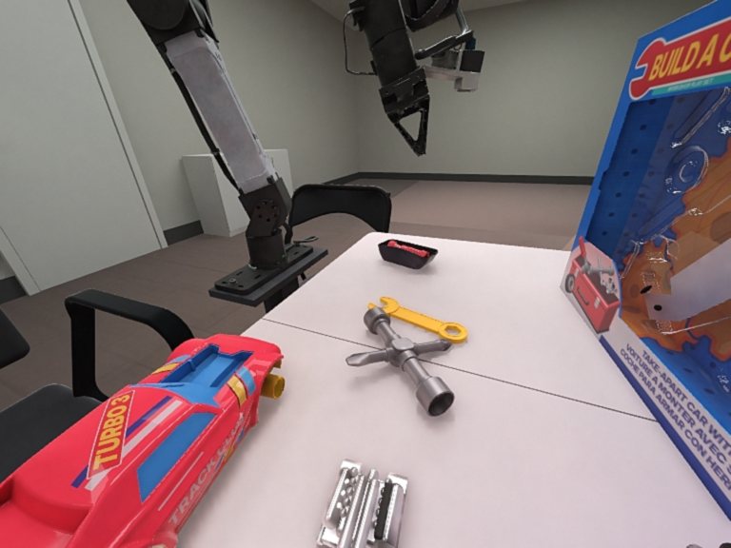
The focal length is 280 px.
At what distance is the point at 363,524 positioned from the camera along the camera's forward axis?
0.161 m

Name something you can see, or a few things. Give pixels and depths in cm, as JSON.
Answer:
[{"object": "black container", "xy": [408, 261], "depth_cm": 50.4}, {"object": "yellow toy wrench", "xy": [442, 326], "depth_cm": 34.7}, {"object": "grey cross wrench", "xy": [401, 347], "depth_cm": 28.6}, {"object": "black chair", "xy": [344, 200], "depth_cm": 110.7}, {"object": "silver engine block", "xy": [356, 511], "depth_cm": 16.8}]

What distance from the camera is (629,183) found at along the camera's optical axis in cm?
35.7

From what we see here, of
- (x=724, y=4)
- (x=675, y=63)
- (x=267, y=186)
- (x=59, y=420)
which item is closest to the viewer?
(x=724, y=4)

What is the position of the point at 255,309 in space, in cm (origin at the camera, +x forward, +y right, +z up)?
(176.4, -69.0, -22.4)

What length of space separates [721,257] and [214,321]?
6.183 feet

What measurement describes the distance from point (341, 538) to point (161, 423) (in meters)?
0.128

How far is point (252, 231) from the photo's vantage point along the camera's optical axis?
0.452 metres

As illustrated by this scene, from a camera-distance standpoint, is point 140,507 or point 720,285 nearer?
point 140,507

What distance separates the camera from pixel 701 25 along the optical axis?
0.741 ft

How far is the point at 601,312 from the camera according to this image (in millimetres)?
326

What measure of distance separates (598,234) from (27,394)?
2.051 m

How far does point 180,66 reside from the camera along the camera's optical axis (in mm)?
359

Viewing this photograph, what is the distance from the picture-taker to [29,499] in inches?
5.79

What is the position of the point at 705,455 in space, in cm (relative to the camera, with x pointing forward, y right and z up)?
(19.3, 23.4, -12.5)

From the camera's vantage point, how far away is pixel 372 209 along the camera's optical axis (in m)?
1.042

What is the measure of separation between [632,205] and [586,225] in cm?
6.0

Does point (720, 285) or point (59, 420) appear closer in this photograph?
point (720, 285)
